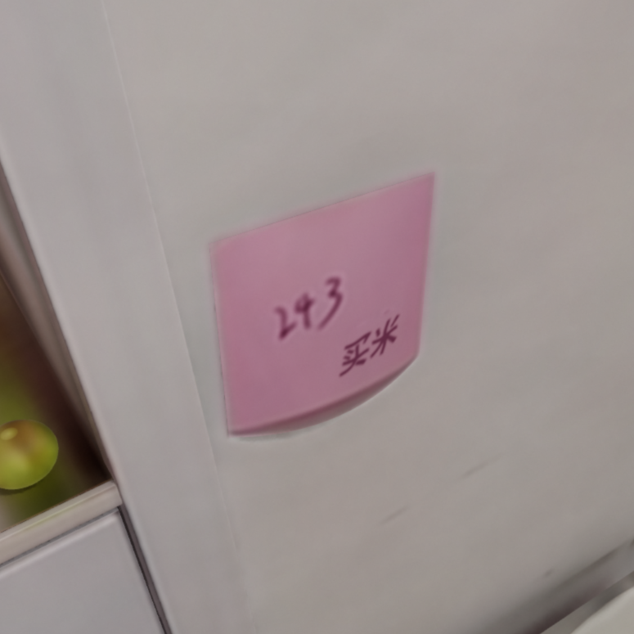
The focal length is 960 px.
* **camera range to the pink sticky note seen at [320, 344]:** 22.5 inches
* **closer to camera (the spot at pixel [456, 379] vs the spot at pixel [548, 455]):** the spot at pixel [456, 379]
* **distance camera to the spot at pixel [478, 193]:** 22.8 inches
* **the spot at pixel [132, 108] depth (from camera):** 16.9 inches
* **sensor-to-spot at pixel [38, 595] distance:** 22.4 inches
